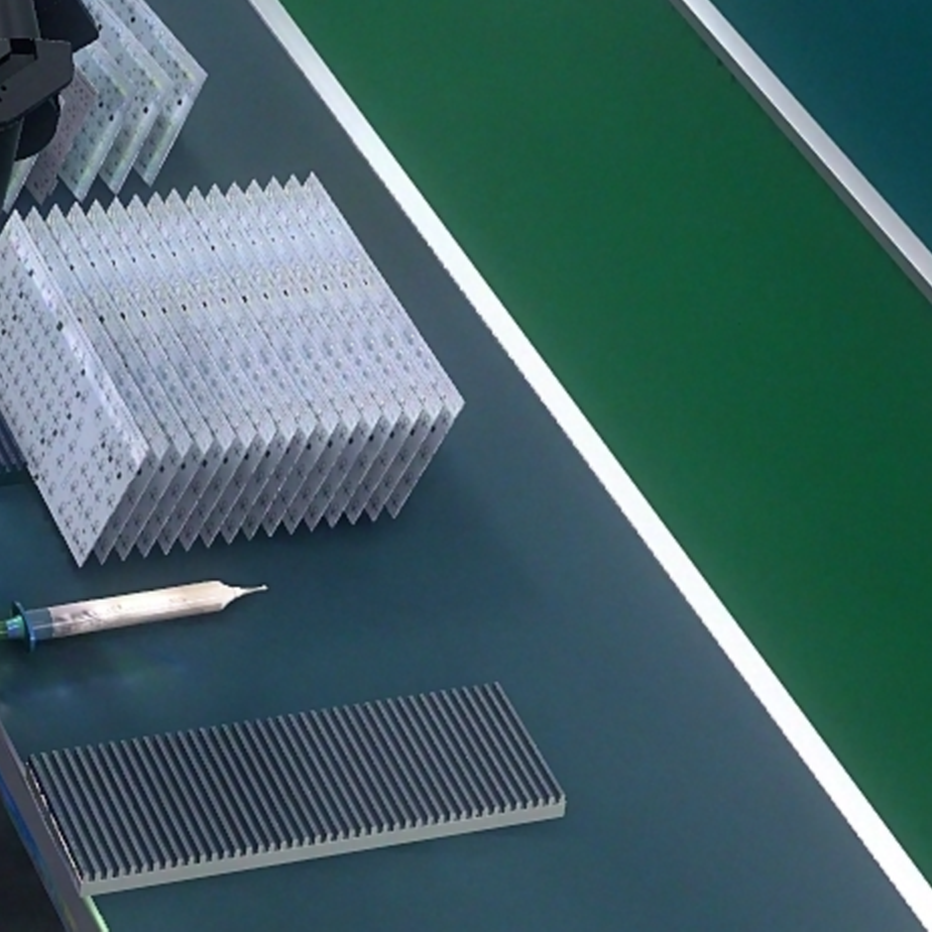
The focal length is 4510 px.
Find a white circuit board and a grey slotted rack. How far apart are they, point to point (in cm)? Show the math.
White circuit board: at (29, 321), depth ~ 396.1 cm
Grey slotted rack: at (168, 828), depth ~ 353.3 cm
Offset across the image ~ 41.9 cm
Depth offset = 396.1 - 353.3 = 42.8 cm
Straight-line distance = sqrt(offset across the image**2 + depth offset**2) = sqrt(41.9**2 + 42.8**2) = 59.9 cm
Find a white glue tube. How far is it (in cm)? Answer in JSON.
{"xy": [109, 618], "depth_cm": 373.8}
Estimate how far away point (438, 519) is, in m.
3.934
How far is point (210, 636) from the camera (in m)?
3.763
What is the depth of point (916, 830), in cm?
367.2
